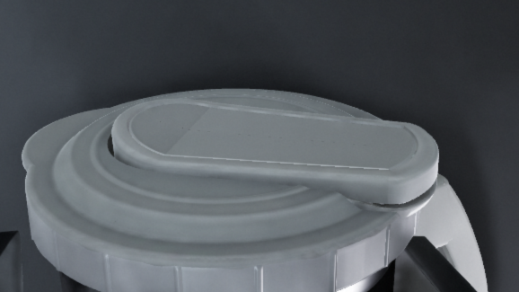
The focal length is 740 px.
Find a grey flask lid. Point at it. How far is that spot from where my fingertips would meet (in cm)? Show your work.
Where the fingertips would meet: at (203, 253), depth ≈ 18.3 cm
Grey flask lid: at (182, 213), depth ≈ 13.6 cm
Ahead = object depth − fingertip depth = 13.6 − 18.3 = -4.7 cm
Right of the fingertips ≈ -0.5 cm
Down from the fingertips ≈ -1.6 cm
Straight-line distance = √(ahead² + right² + down²) = √((-4.7)² + (-0.5)² + (-1.6)²) = 5.0 cm
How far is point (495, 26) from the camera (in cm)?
19.8
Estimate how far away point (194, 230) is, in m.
0.133
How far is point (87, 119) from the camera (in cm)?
18.9
